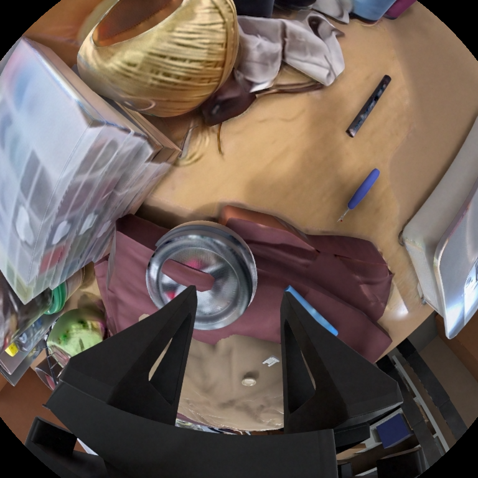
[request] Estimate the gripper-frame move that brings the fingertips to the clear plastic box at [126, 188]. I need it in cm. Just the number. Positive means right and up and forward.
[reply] -7, 5, 3
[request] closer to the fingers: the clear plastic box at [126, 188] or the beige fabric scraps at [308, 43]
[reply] clear plastic box
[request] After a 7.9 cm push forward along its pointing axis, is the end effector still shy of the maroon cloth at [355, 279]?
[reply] No
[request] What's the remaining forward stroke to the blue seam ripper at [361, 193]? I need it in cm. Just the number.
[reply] 8
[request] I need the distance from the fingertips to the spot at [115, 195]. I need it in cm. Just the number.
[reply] 10
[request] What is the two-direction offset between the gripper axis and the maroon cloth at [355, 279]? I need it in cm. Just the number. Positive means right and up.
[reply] 11, -3
